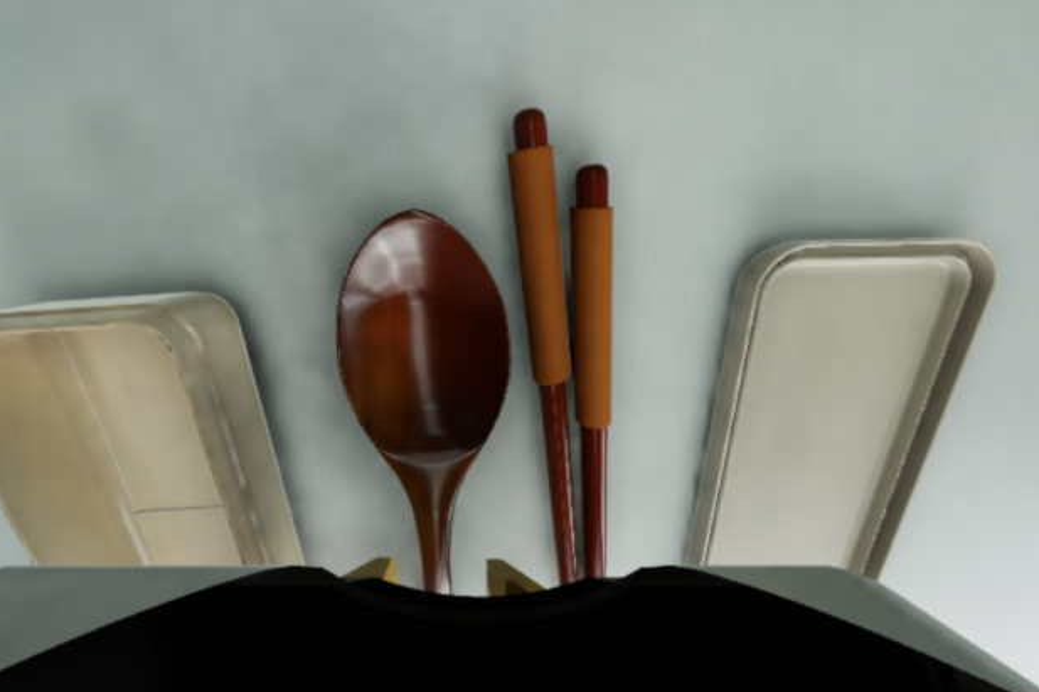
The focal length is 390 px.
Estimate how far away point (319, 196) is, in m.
0.089
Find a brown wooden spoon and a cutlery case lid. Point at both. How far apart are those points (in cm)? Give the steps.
Brown wooden spoon: pixel (418, 295), depth ≈ 9.2 cm
Cutlery case lid: pixel (792, 436), depth ≈ 10.6 cm
Gap in the image plane ≈ 10.6 cm
Depth gap = 10.6 - 9.2 = 1.4 cm
Total distance = √(gap in the image plane² + depth gap²) = √(10.6² + 1.4²) = 10.7 cm
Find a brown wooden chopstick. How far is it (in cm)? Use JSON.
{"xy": [539, 273], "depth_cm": 8.6}
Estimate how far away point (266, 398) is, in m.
0.105
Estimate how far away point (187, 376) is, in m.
0.077
